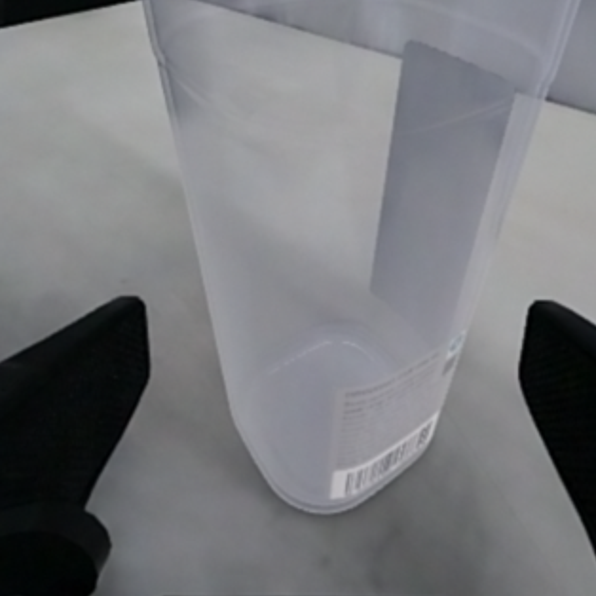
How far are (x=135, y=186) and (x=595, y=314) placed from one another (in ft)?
0.774

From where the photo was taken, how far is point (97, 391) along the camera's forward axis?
0.357 ft

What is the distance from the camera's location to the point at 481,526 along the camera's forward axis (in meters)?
0.161

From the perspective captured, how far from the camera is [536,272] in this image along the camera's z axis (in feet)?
0.743

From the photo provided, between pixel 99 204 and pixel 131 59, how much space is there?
22.2cm

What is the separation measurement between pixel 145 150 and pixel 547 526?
274 millimetres

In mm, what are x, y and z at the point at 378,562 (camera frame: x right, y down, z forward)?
(23, 66, 157)

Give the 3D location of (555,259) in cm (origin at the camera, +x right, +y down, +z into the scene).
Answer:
(12.1, -2.2, 23.2)

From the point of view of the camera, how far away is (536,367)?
11.4 centimetres

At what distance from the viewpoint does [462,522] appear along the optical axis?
0.530ft

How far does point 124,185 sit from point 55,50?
10.18 inches

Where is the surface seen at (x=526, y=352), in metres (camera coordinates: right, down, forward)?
(0.053, 0.010, 0.119)

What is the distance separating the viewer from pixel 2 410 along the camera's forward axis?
0.262ft

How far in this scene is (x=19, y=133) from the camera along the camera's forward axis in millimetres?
330

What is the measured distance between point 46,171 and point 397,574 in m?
0.267

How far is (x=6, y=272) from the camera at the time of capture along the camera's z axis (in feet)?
0.788

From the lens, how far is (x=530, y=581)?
0.497ft
